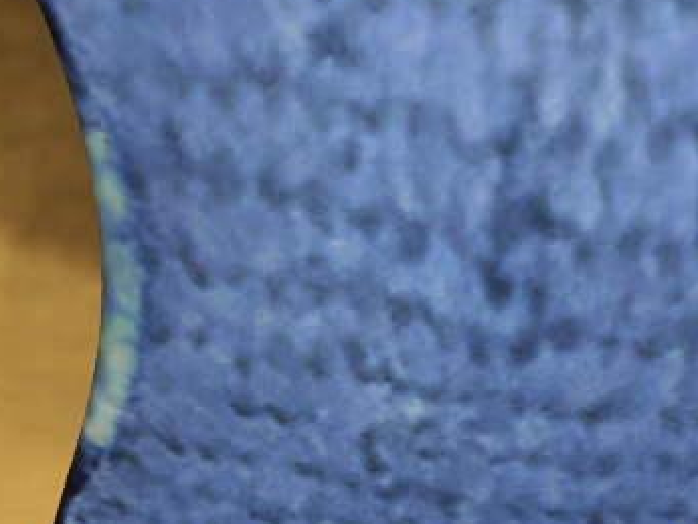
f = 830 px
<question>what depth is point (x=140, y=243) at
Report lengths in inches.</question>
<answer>2.5</answer>
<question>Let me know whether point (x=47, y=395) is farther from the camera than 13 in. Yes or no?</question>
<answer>No.</answer>
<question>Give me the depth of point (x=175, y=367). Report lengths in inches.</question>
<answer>2.8</answer>
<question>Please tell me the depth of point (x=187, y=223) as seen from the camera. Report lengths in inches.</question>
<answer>2.5</answer>
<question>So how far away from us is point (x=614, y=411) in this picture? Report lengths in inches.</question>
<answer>2.7</answer>
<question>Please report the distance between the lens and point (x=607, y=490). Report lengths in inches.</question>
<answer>2.9</answer>
